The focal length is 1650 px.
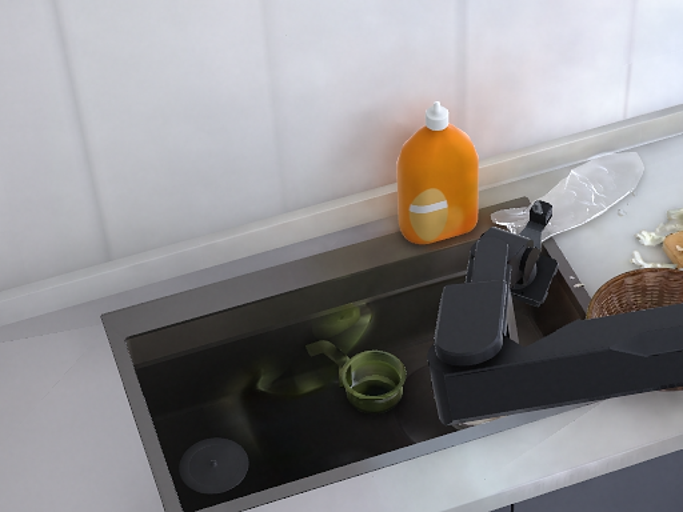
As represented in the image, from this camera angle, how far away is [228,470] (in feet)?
8.607

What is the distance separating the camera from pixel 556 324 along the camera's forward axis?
2706 millimetres

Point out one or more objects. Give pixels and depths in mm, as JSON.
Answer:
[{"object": "orange soap bottle", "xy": [422, 172], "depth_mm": 2564}, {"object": "clear plastic bag", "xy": [600, 182], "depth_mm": 2755}, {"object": "green colander", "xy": [366, 380], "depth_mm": 2737}]

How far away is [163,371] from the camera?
2635 mm

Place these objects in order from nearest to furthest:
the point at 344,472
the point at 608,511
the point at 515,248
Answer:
the point at 515,248 → the point at 344,472 → the point at 608,511

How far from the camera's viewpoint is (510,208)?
272.8 centimetres

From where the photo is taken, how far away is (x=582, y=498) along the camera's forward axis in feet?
8.119

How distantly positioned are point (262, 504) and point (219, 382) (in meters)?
0.403

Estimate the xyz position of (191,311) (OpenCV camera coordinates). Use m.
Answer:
(-0.237, 0.087, 2.600)

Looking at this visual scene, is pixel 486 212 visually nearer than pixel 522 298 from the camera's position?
No

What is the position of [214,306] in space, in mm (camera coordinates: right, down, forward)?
(-202, 79, 2606)

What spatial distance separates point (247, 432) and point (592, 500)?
57.0 cm

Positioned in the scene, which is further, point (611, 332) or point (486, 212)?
point (486, 212)

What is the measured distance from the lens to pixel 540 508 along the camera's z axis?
2456mm

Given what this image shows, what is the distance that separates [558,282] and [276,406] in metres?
0.503

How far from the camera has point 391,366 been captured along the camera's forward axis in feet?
8.926

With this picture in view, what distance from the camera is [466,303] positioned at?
2026 mm

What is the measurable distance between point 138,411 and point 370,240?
0.492m
